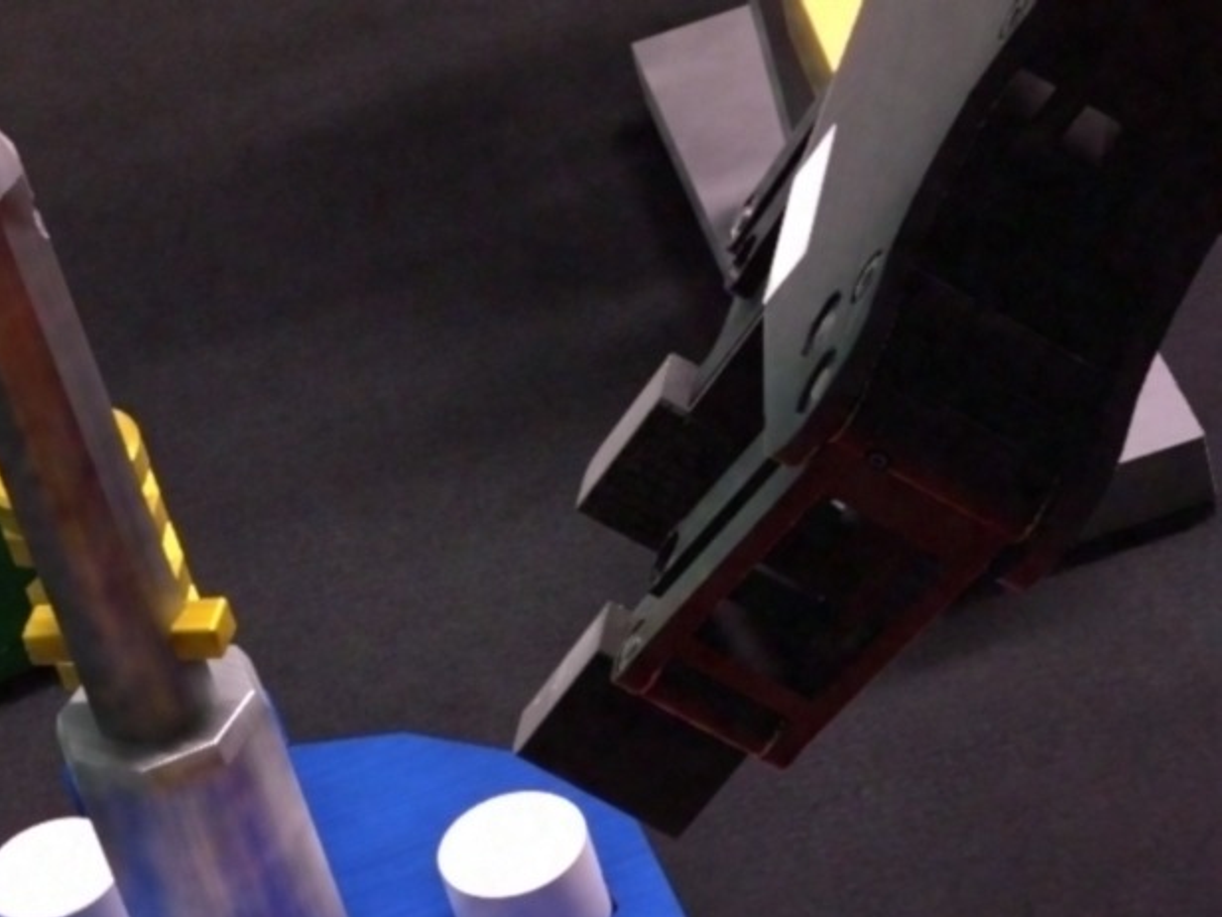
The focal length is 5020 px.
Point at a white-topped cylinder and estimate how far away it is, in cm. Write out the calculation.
Position in the image: (524, 862)
Endpoints: (452, 907), (596, 859)
Span in the image = √((596 − 452)² + (907 − 859)²) = 152 px
Actual span ≈ 1.8 cm
Distance = focal length × actual span ÷ span in the image = 5020 × 1.8 ÷ 152 = 59.4 cm
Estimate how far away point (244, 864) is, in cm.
56.7
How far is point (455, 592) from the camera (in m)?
0.690
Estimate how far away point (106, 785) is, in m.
0.560
